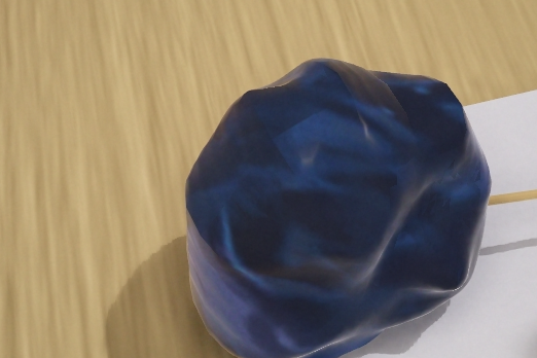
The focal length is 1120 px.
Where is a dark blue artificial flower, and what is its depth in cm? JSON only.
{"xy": [347, 243], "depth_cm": 25.7}
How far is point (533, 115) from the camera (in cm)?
34.7
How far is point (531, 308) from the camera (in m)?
0.305
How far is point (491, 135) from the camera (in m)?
0.344
